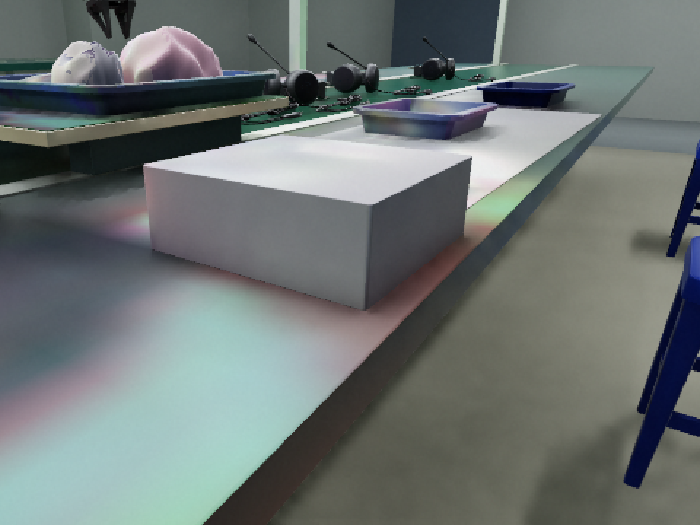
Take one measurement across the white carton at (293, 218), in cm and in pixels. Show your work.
Physical span ≈ 21.7 cm
Opposite edges: (147, 203), (459, 237)
Apparent span = √((459 - 147)² + (237 - 203)²) = 314 px
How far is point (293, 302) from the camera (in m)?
0.311
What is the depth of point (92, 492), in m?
0.180
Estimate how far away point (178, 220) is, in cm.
36.3
